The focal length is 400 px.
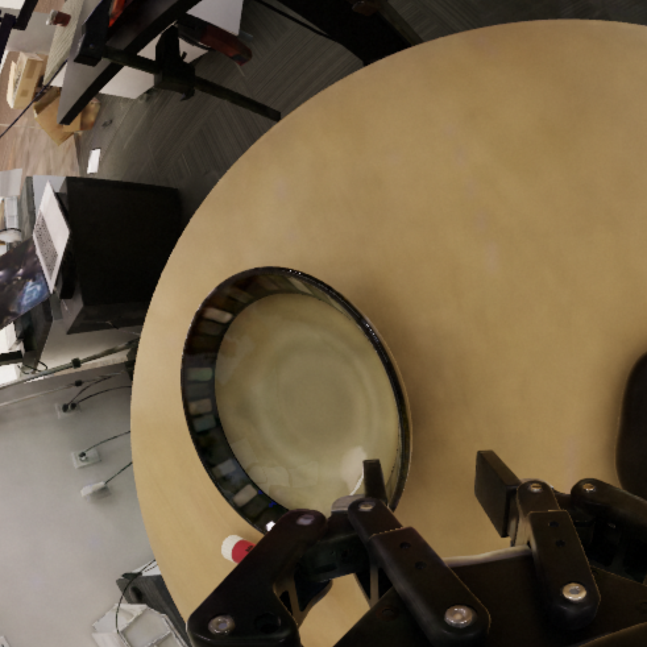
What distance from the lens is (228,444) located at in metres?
0.327

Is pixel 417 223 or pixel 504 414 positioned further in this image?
pixel 417 223

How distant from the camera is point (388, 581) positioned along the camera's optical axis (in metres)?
0.087

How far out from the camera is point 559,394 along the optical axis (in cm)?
20.3

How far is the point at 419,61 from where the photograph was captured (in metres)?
0.233

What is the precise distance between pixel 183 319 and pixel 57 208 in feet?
3.347

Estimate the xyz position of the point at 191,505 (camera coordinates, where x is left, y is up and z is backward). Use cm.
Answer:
(16.5, -21.8, -43.7)

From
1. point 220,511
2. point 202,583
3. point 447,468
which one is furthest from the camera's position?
point 202,583

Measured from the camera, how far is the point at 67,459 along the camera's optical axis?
4.430 feet

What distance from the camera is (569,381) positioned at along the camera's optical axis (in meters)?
0.199

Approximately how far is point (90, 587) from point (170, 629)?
484 millimetres

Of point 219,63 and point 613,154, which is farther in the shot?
point 219,63

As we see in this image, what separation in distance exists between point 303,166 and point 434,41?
137 millimetres

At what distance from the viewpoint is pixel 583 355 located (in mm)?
194

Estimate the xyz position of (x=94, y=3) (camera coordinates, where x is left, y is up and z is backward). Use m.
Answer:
(0.307, 0.434, -0.356)

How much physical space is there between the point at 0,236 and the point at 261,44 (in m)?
1.313

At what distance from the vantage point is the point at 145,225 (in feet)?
4.498
